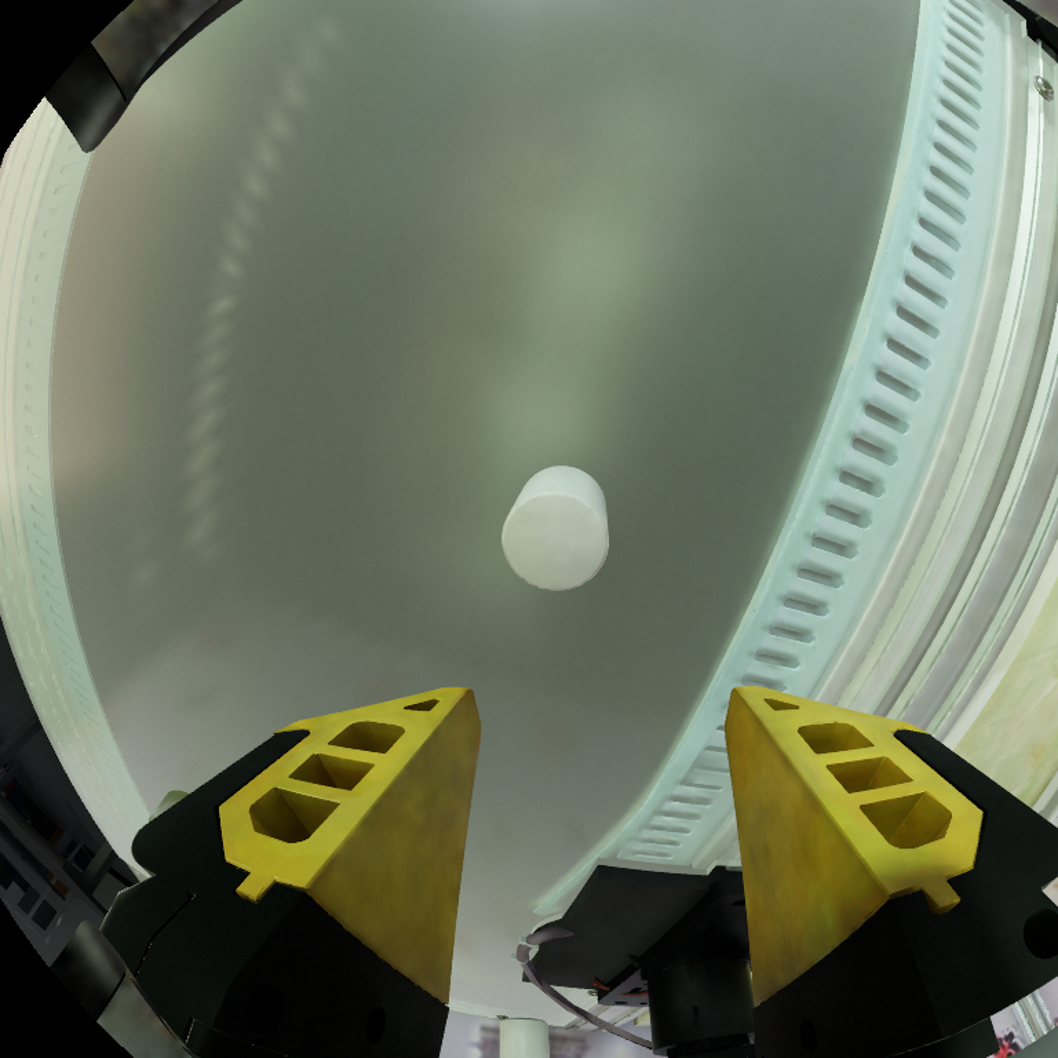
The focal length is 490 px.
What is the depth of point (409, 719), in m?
0.073
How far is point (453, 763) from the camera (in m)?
0.078
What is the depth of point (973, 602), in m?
0.150
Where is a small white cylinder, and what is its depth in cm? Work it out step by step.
Location: (572, 550)
Endpoints: (512, 505), (607, 552)
Span in pixels = √((607 − 512)² + (552 − 505)²) = 106 px
True span ≈ 2.3 cm
Depth = focal length × true span ÷ span in pixels = 490 × 2.3 ÷ 106 = 10.6 cm
